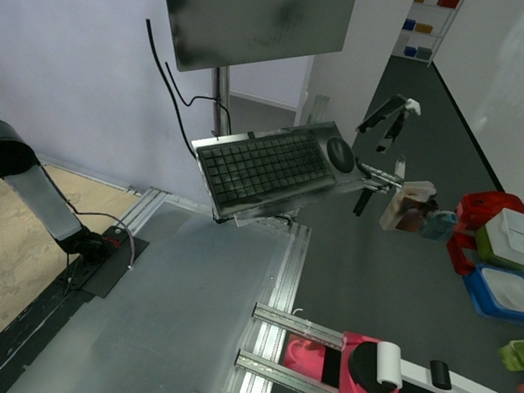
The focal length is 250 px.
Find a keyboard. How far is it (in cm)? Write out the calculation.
Location: (299, 160)
Edges: (258, 137), (276, 201)
Size in pixels = sqrt((276 - 258)**2 + (201 - 137)**2) = 66 px
Actual size ~ 14.8 cm
Distance = focal length * actual size / size in pixels = 250 * 14.8 / 66 = 56.1 cm
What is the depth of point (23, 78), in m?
0.783
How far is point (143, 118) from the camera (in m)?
0.733
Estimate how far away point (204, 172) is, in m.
0.489
